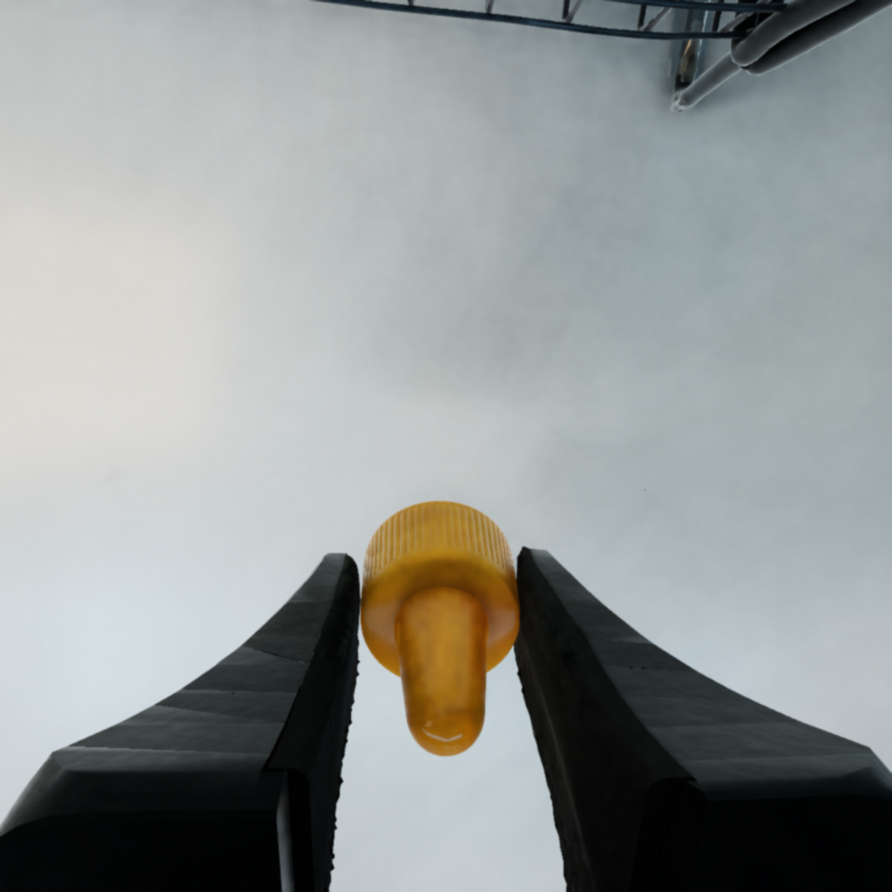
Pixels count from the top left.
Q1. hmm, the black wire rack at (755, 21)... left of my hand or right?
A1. Right, as far as I can tell.

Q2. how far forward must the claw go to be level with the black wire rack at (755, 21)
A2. The black wire rack at (755, 21) is 0.013 meters ahead.

